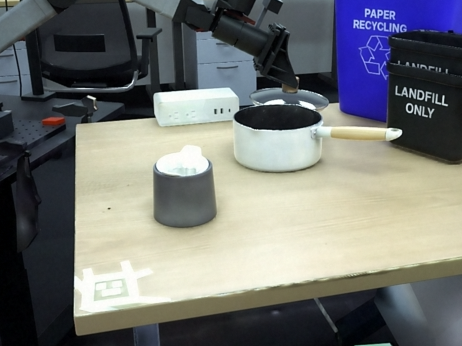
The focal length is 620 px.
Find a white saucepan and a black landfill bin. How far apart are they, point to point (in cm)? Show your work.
White saucepan: pixel (269, 127), depth ≈ 121.9 cm
Black landfill bin: pixel (422, 100), depth ≈ 111.6 cm
Gap across the image ≈ 27.7 cm
Depth gap = 121.9 − 111.6 = 10.3 cm
Total distance = √(gap across the image² + depth gap²) = √(27.7² + 10.3²) = 29.6 cm
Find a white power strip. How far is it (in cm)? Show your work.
Pixel: (167, 109)
Edge pixels: (154, 110), (239, 103)
Span in the image = √((239 − 154)² + (110 − 103)²) = 85 px
Real span ≈ 18.4 cm
Depth = focal length × real span / span in the image = 620 × 18.4 / 85 = 134.2 cm
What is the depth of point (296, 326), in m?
1.891
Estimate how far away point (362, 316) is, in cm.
153.3
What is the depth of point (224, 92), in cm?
138.0
